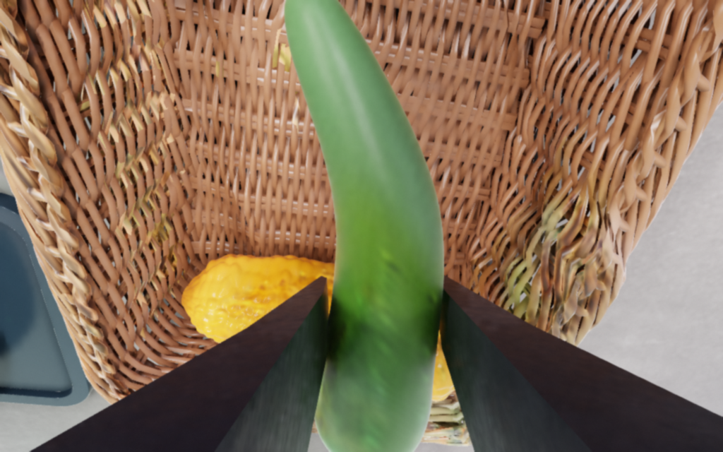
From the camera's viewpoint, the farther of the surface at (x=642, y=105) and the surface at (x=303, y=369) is the surface at (x=642, y=105).
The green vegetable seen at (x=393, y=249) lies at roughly 8.7 centimetres from the camera.
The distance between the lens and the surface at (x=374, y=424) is 11.2 centimetres.
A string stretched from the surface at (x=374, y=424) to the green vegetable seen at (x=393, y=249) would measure 5.0 centimetres.
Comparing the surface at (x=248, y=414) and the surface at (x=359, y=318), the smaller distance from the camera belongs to the surface at (x=248, y=414).
